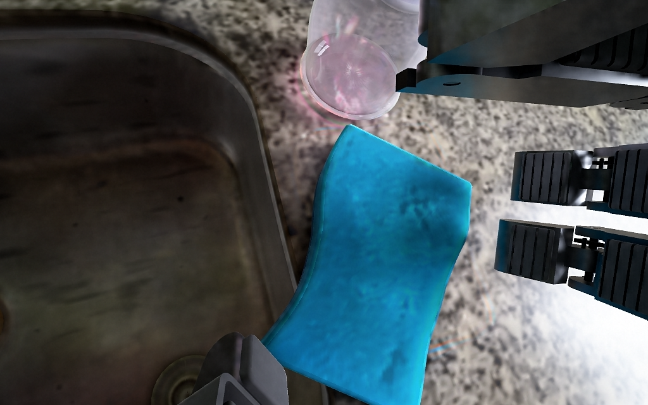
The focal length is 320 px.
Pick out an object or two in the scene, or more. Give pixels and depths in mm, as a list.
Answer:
- blue sponge (365, 294): 132 mm

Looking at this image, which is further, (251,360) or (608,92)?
(251,360)

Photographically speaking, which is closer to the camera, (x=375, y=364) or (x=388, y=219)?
(x=375, y=364)

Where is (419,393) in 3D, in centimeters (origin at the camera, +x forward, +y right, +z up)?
(12.3, 3.7, -7.4)

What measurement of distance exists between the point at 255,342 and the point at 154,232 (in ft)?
0.766

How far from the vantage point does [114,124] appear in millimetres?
286

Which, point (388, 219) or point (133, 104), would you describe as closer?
point (388, 219)

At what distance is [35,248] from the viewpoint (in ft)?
0.863

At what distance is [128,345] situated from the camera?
0.832 ft

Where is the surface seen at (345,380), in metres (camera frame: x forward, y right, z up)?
(0.119, 0.008, -0.067)

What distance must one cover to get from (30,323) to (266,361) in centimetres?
26.5

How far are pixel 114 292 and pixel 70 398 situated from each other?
0.077 meters

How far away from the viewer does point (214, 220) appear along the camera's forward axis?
0.983 ft

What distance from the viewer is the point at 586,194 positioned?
0.430ft

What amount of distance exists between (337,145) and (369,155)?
0.017 metres

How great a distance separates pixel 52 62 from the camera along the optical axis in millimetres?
219

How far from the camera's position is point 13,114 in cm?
24.6

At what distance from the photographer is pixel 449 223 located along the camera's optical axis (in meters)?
0.152
